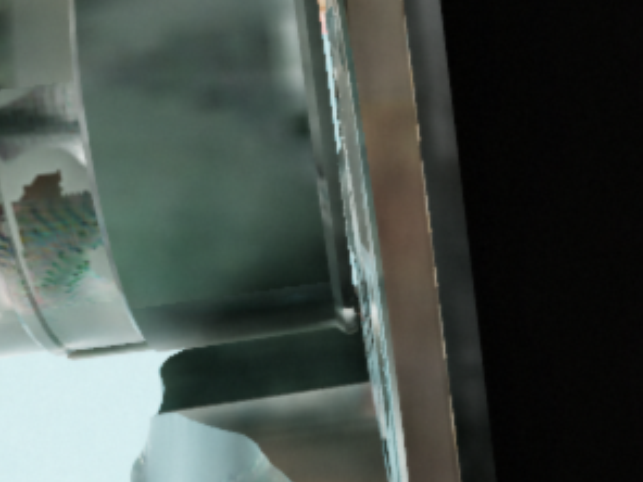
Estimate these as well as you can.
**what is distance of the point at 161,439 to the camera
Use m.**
0.266 meters.

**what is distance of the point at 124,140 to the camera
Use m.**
0.226 meters.

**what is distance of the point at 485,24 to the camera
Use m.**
0.178 meters.

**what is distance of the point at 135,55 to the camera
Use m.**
0.226 meters.

